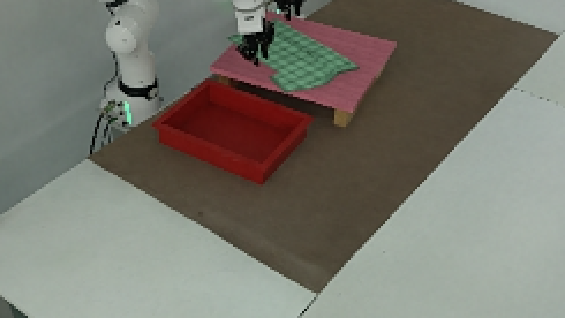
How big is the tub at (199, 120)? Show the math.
Physical size ≈ 37.8 cm
Opposite edges: (175, 104), (290, 152)
Size in pixels = √((290 − 175)² + (152 − 104)²) = 125 px
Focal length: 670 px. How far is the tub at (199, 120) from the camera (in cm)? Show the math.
Depth = focal length × physical size ÷ size in pixels = 670 × 37.8 ÷ 125 = 202.6 cm
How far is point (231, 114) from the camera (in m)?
2.099
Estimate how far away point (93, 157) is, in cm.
193.6
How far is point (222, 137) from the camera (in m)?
2.012
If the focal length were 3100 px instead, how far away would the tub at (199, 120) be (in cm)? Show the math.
Depth = focal length × physical size ÷ size in pixels = 3100 × 37.8 ÷ 125 = 937.4 cm
